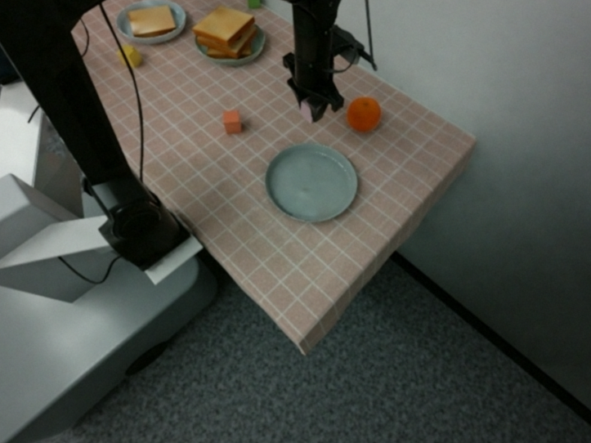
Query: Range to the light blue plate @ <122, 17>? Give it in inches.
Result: 30.5 inches
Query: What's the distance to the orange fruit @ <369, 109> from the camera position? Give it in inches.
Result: 23.3 inches
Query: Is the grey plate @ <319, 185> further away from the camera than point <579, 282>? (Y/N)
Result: N
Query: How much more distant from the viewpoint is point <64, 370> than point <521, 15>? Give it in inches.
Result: 12.4 inches
